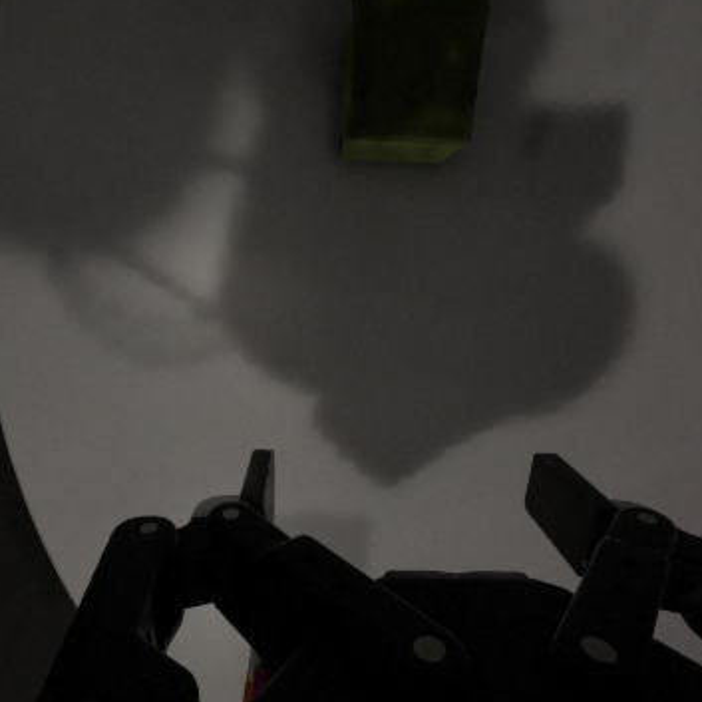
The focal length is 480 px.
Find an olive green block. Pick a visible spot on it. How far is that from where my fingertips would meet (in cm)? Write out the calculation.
Where the fingertips would meet: at (396, 459), depth ~ 17.3 cm
Olive green block: at (410, 118), depth ~ 20.3 cm
Forward = object depth - fingertip depth = 20.3 - 17.3 = 3.0 cm
Right of the fingertips ~ 1.3 cm
Down from the fingertips ~ -14.2 cm
Straight-line distance = sqrt(forward**2 + right**2 + down**2) = sqrt(3.0**2 + 1.3**2 + (-14.2)**2) = 14.6 cm
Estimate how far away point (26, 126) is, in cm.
25.0
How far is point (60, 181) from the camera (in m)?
0.259
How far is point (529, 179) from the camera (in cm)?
25.7
